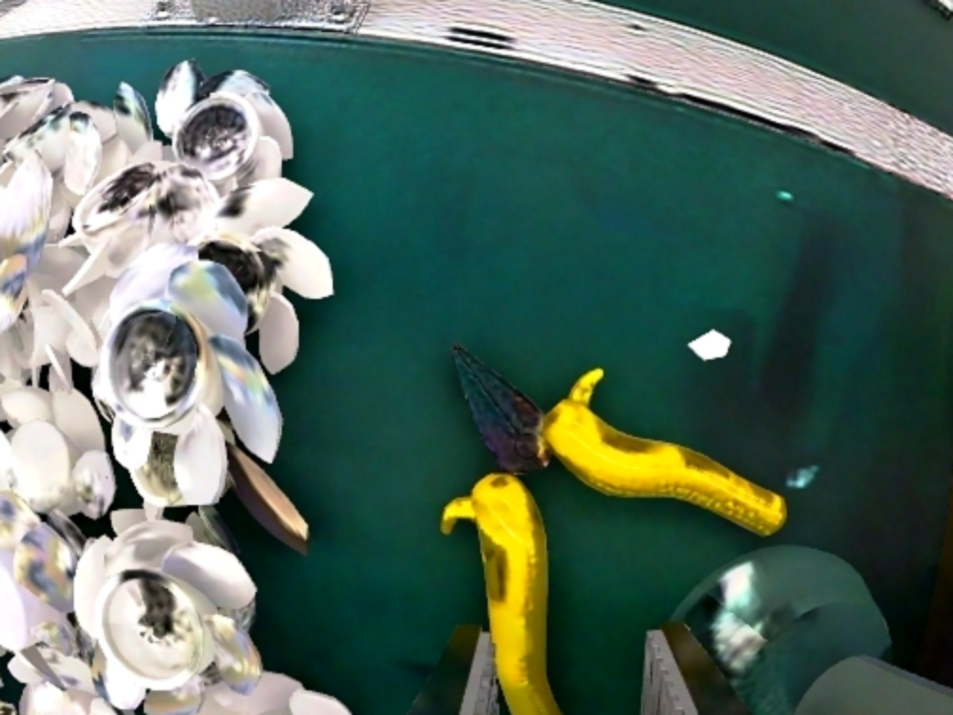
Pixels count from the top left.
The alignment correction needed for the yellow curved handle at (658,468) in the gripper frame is 0.024 meters to the right and 0.037 meters up.
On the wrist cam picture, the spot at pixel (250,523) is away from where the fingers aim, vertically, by 0.018 meters up.
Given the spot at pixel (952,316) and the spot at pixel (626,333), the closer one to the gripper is the spot at pixel (626,333).
